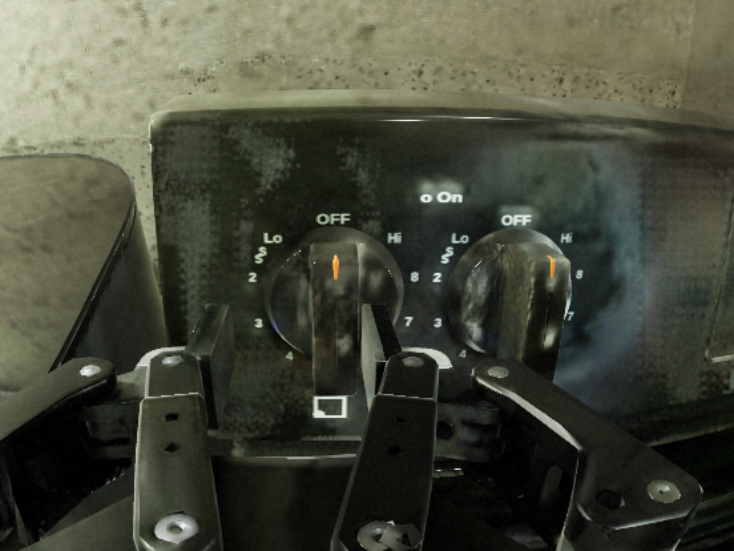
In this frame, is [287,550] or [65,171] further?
[65,171]

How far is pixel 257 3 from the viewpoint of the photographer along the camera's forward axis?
0.245 m

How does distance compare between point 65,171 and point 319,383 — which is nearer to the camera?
point 319,383

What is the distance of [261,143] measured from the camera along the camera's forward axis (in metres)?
0.183

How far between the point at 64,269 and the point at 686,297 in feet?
0.890

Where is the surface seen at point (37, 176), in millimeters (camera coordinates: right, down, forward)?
(-174, -51, 232)

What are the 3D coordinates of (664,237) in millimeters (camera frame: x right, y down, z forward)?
(135, -15, 208)

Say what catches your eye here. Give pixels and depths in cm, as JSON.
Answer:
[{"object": "stove knob", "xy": [327, 333], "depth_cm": 16.6}]

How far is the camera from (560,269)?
167mm

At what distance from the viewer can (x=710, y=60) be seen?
274 mm

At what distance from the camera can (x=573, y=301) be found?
0.699ft

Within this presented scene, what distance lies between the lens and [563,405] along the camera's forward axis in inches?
3.81

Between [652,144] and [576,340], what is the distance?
9.1 cm

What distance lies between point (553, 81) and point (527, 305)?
6.84 inches

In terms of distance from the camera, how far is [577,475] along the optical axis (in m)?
0.078

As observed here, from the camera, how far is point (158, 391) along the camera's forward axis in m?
0.096

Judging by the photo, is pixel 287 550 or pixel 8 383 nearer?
pixel 287 550

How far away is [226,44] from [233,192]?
0.120m
